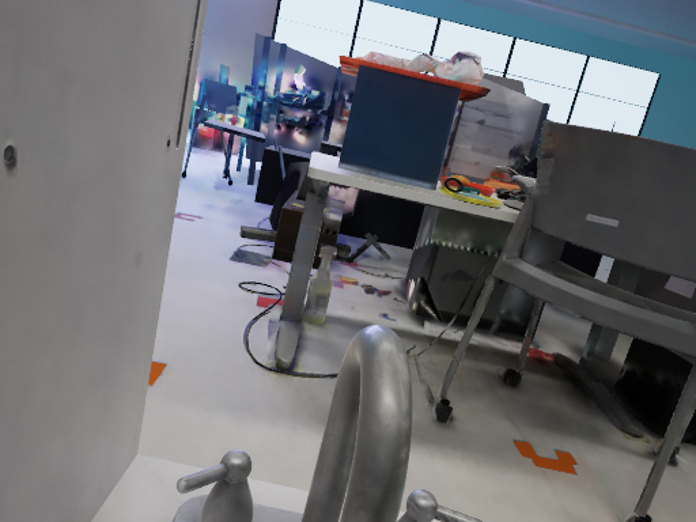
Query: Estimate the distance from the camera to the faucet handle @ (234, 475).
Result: Looks like 269 millimeters.
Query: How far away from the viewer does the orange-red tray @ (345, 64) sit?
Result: Estimated at 1421 millimeters.
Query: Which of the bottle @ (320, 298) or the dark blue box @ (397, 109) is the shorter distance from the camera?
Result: The dark blue box is the nearer one.
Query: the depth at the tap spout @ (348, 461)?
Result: Maybe 266 millimeters.
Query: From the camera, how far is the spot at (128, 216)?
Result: The camera is 248 millimeters from the spot at (128, 216).
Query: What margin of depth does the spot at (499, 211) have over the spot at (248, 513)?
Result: Approximately 1078 millimeters.
